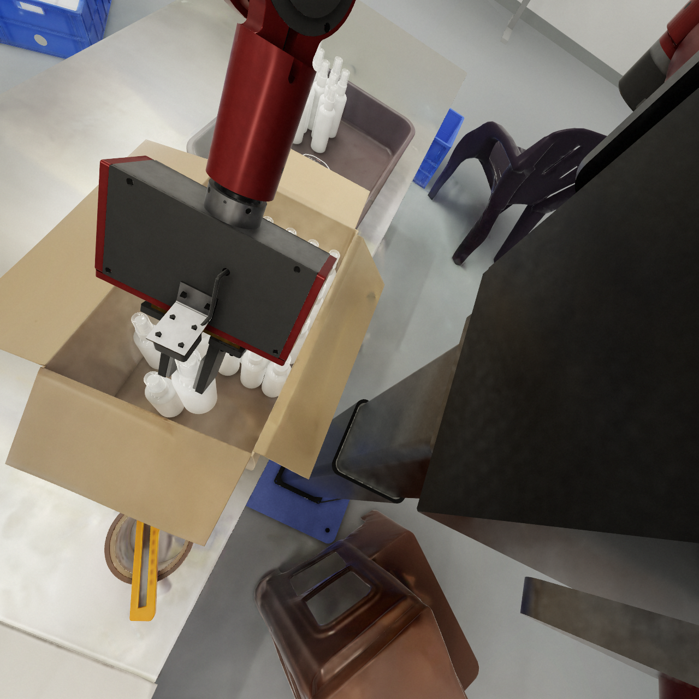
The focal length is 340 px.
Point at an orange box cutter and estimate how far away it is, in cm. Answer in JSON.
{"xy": [144, 557], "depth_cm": 41.9}
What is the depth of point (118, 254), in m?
0.23
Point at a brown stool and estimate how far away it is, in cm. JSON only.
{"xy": [406, 597], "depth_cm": 76.1}
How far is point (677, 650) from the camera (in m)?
0.10
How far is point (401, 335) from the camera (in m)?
1.77
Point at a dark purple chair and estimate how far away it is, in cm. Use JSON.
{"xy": [540, 160], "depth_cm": 153.7}
